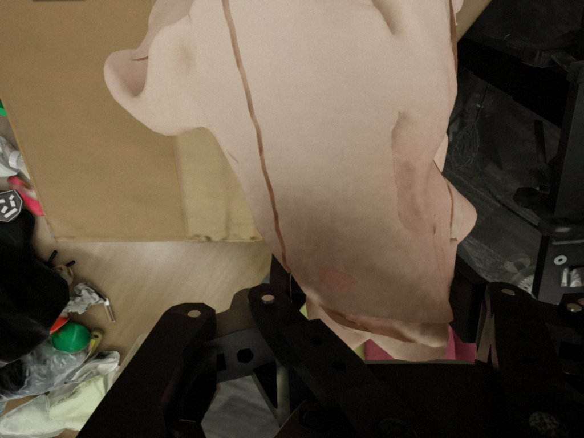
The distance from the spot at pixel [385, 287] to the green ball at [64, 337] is 845 mm.
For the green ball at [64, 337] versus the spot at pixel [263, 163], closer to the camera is the spot at pixel [263, 163].
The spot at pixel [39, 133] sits 354 mm from the camera.
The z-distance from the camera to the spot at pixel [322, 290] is 115 mm.
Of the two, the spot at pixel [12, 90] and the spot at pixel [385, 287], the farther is the spot at pixel [12, 90].
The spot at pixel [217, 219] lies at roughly 393 mm from the camera.
